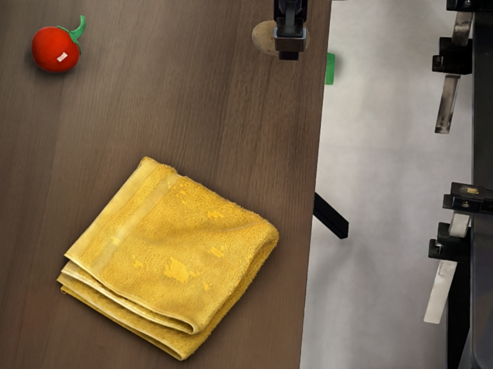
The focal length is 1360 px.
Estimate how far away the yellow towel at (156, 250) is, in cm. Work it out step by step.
Real size ≈ 17.5 cm
Endpoints: (97, 217), (240, 299)
Apparent size = √((240 − 97)² + (299 − 217)²) = 165 px
Depth = focal length × real size ÷ apparent size = 1360 × 17.5 ÷ 165 = 144.2 cm
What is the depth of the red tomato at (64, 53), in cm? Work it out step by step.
Real size ≈ 5.0 cm
Endpoints: (55, 26), (69, 69)
Apparent size = √((69 − 55)² + (69 − 26)²) = 45 px
Depth = focal length × real size ÷ apparent size = 1360 × 5.0 ÷ 45 = 151.1 cm
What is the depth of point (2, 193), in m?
1.459
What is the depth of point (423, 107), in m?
2.395
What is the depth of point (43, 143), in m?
1.494
